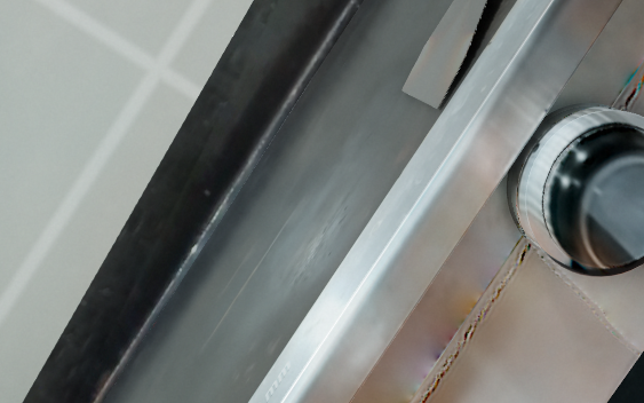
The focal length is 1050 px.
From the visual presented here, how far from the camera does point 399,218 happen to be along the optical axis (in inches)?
17.99

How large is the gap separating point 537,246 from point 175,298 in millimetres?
441

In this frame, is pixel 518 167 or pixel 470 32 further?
pixel 470 32

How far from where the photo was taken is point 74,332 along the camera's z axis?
881 millimetres

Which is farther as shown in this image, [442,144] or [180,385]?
[180,385]

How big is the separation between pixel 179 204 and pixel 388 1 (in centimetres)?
24.4

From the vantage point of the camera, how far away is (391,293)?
0.458 metres

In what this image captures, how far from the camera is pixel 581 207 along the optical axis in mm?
446

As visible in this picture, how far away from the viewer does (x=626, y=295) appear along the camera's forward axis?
1.620 feet

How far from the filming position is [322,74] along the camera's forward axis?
840 mm

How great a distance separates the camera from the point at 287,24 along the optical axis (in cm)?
85.3

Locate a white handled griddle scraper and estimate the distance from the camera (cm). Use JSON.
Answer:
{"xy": [432, 73], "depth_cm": 57.1}

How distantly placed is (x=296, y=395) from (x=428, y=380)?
0.065 metres

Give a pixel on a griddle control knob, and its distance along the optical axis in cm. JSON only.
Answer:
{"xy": [589, 155], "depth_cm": 44.1}

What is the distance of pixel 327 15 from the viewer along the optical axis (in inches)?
33.74

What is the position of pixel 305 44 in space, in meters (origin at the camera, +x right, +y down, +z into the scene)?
(-0.013, -0.129, 0.859)

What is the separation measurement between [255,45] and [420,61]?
277 mm

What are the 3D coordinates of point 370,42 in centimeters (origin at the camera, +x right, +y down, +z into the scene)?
(3.5, -11.5, 75.7)

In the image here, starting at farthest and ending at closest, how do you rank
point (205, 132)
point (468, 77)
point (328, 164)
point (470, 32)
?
point (205, 132) → point (328, 164) → point (470, 32) → point (468, 77)
